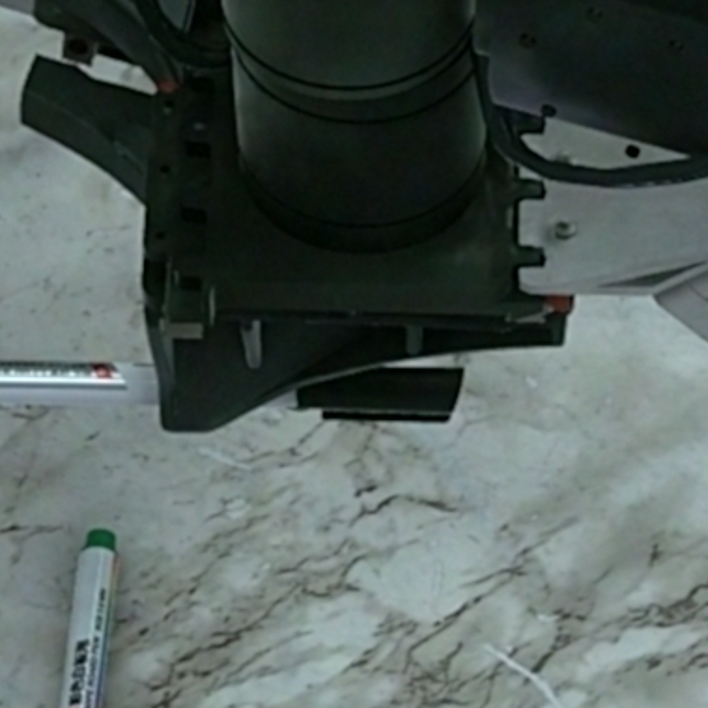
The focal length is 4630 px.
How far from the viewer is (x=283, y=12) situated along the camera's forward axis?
39.45 inches

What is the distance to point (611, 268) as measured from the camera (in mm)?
1057

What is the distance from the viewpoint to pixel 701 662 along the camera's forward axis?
1319 mm

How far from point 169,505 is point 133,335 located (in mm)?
60

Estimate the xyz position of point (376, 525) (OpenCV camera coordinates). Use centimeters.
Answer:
(0.6, 4.9, 133.5)

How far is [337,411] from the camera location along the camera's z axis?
1162 mm

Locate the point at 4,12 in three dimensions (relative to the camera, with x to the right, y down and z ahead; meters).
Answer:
(-0.108, -0.105, 1.429)

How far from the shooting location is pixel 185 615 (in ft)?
4.303

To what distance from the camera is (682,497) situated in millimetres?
1350

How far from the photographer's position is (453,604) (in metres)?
1.322

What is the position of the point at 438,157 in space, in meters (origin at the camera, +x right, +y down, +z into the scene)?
(0.019, -0.044, 1.047)

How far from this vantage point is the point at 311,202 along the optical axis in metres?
1.054

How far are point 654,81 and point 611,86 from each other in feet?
0.033

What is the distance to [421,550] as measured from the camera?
1331mm
